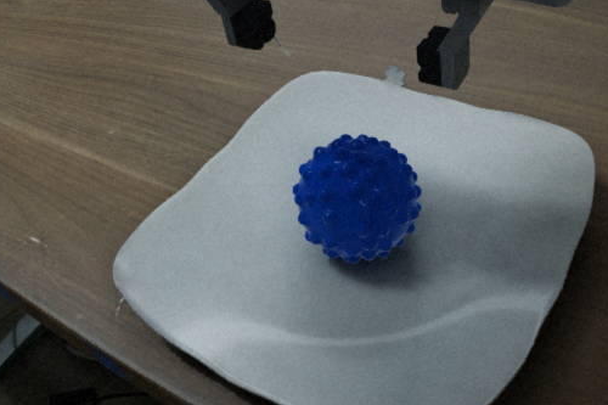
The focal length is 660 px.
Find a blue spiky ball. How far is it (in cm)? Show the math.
Pixel: (362, 184)
Opposite edges: (346, 133), (370, 260)
Size in pixels = sqrt((370 - 346)**2 + (260 - 133)**2) = 129 px
Actual size ~ 6.1 cm
Distance from the camera = focal length * actual size / size in pixels = 660 * 6.1 / 129 = 31.2 cm
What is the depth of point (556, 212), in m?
0.306
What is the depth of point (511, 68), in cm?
43.2
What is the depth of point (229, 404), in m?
0.281
